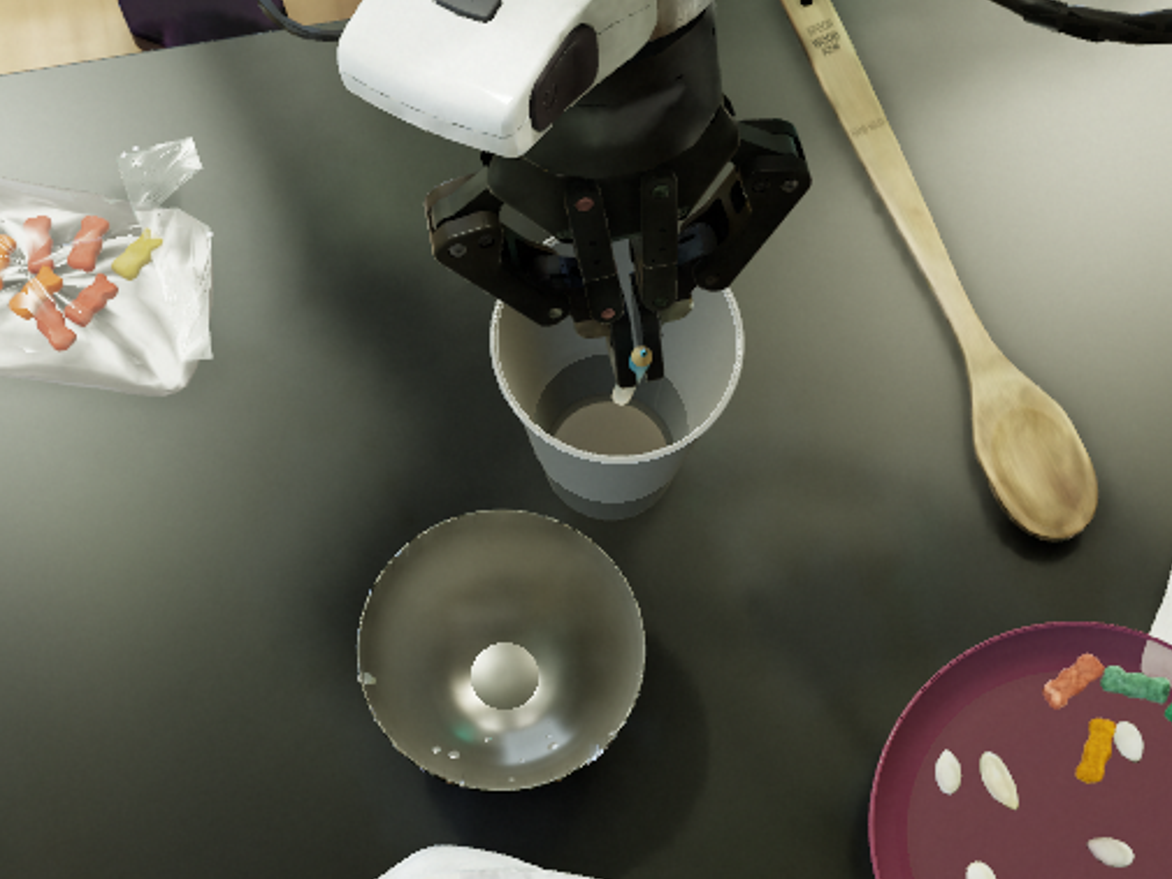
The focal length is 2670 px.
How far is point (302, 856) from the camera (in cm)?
116.6
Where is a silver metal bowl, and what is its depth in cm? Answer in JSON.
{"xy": [462, 620], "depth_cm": 118.1}
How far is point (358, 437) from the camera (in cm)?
120.2
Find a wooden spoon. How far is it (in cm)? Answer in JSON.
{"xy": [1006, 427], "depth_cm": 120.9}
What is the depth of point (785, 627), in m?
1.20
